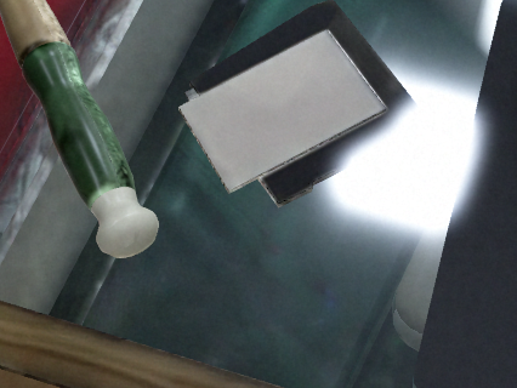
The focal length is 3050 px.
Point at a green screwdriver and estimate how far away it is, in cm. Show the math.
Pixel: (98, 144)
Opposite edges: (16, 58), (65, 34)
Apparent span = √((65 - 16)² + (58 - 34)²) = 55 px
True span ≈ 1.3 cm
Distance = focal length · true span / apparent span = 3050 · 1.3 / 55 = 72.1 cm
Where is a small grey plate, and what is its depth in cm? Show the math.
Pixel: (263, 117)
Opposite edges: (210, 163), (380, 58)
Apparent span = √((380 - 210)² + (163 - 58)²) = 200 px
True span ≈ 5.1 cm
Distance = focal length · true span / apparent span = 3050 · 5.1 / 200 = 77.8 cm
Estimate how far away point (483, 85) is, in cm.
73.0
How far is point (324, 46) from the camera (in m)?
0.753
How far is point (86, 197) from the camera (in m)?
0.727
